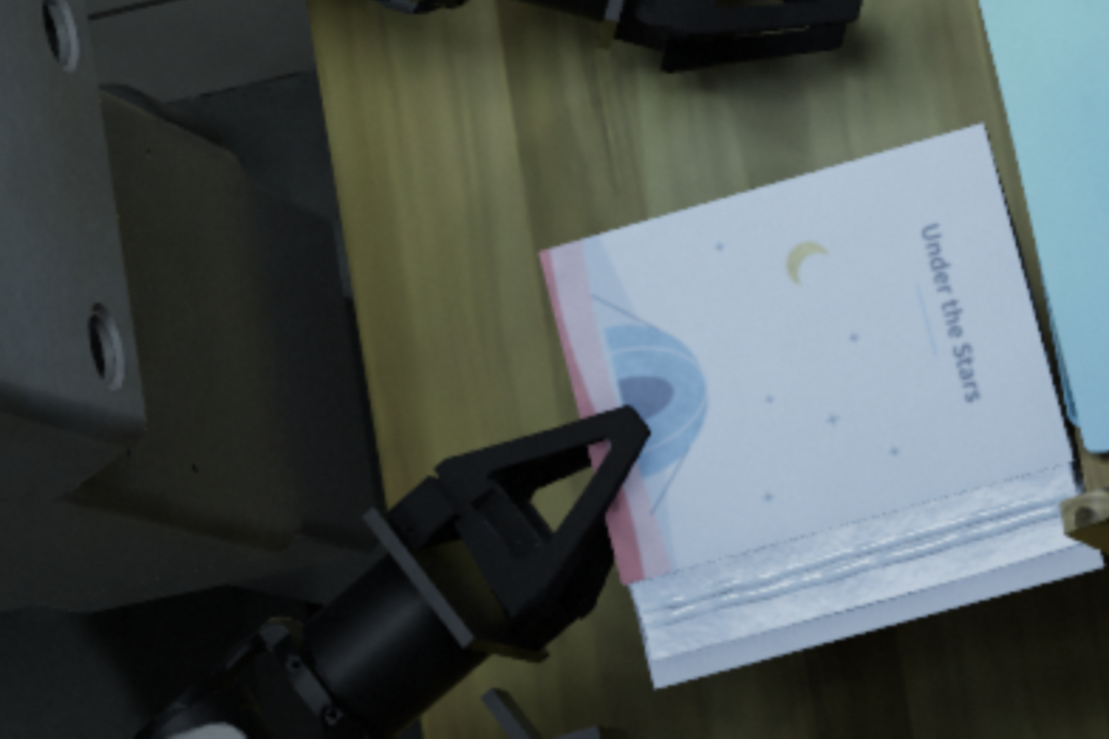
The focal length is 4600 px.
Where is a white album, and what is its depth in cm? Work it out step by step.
Pixel: (782, 443)
Endpoints: (759, 186), (879, 628)
Apparent span = √((879 − 759)² + (628 − 186)²) = 458 px
Physical span ≈ 17.6 cm
Distance from the camera = focal length × physical span / apparent span = 4600 × 17.6 / 458 = 176.8 cm
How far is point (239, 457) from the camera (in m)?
1.97
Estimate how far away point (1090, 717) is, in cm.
194.8
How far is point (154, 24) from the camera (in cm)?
289.7
